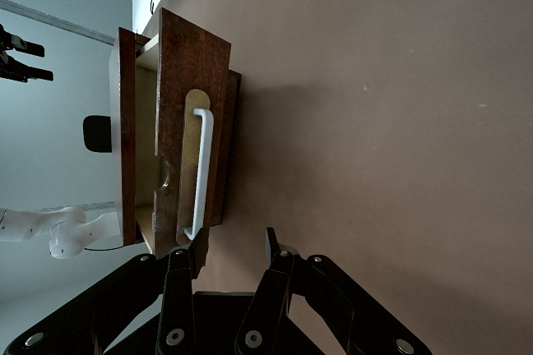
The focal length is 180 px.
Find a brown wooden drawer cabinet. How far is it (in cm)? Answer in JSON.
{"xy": [166, 203], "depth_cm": 23.0}
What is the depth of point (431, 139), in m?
0.17
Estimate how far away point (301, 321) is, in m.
0.29
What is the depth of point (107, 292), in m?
0.08
